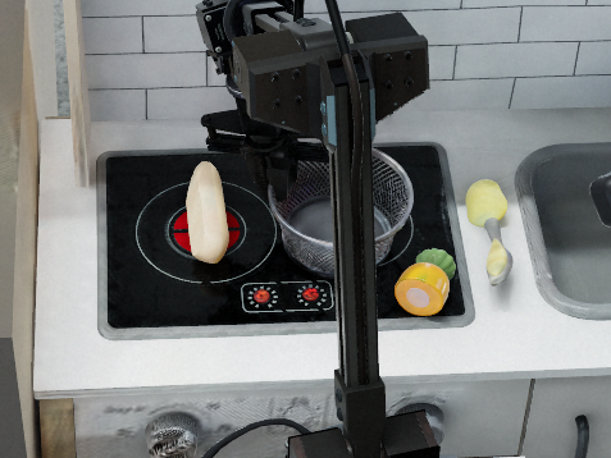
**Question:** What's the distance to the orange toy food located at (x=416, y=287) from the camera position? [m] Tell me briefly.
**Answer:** Maybe 1.41 m.

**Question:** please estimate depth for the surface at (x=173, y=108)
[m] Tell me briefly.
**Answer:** Its depth is about 1.57 m.

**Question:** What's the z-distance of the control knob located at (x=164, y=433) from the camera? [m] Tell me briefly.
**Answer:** Roughly 1.41 m.

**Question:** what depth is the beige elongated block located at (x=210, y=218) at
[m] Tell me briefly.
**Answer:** 1.45 m from the camera.

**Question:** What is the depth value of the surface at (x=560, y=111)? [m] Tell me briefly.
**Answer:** Approximately 1.60 m.

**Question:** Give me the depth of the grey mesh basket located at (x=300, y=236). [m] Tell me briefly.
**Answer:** Roughly 1.41 m from the viewpoint.

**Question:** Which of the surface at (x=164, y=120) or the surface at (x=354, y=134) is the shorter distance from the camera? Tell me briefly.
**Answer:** The surface at (x=354, y=134) is in front.

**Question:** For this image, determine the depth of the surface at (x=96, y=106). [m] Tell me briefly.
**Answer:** It's about 1.56 m away.

